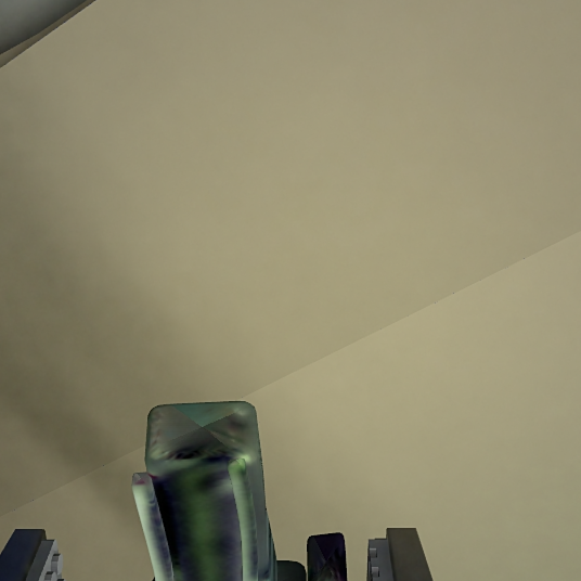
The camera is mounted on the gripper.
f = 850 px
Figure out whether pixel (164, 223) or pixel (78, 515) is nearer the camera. Should be pixel (164, 223).
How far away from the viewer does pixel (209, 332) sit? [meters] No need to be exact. The camera is 0.29 m from pixel (209, 332).
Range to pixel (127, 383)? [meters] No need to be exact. 0.30 m, roughly.
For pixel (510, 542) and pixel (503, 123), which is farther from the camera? Pixel (510, 542) is farther.
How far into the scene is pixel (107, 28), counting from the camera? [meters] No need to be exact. Maybe 0.23 m.
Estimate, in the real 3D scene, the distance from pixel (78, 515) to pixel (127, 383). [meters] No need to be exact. roughly 0.08 m
